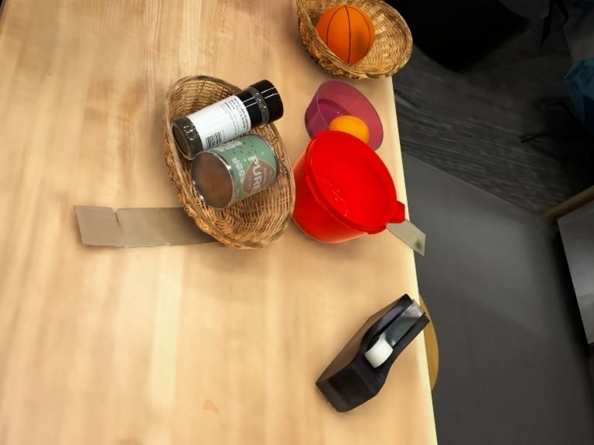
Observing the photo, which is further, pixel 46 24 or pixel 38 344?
pixel 46 24

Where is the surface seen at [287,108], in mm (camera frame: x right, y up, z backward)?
(-13, 158, -1005)

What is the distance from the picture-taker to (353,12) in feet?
3.45

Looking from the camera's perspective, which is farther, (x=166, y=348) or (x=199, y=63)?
(x=199, y=63)

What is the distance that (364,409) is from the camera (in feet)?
2.74

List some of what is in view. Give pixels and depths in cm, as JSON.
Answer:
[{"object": "cardboard strip", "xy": [138, 228], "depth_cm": 76.2}, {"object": "brown wicker basket", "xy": [277, 229], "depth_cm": 81.0}, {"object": "red bowl", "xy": [360, 191], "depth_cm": 96.5}, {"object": "black tape dispenser", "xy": [352, 383], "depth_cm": 78.4}, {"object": "seasoning bottle", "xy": [227, 125], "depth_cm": 81.3}]

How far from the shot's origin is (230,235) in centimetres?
82.4

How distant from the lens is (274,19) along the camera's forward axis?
108.4 centimetres

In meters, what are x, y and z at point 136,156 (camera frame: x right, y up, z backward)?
(-0.179, 0.074, -0.807)

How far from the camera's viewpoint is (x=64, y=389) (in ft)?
2.10

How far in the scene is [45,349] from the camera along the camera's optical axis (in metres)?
0.65

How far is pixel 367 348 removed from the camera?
2.686 ft

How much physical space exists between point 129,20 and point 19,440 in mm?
527

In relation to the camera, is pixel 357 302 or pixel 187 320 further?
pixel 357 302

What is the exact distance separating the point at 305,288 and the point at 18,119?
371 mm

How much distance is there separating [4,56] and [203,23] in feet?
0.98

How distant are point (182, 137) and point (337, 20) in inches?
14.28

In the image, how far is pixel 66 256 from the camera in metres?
0.70
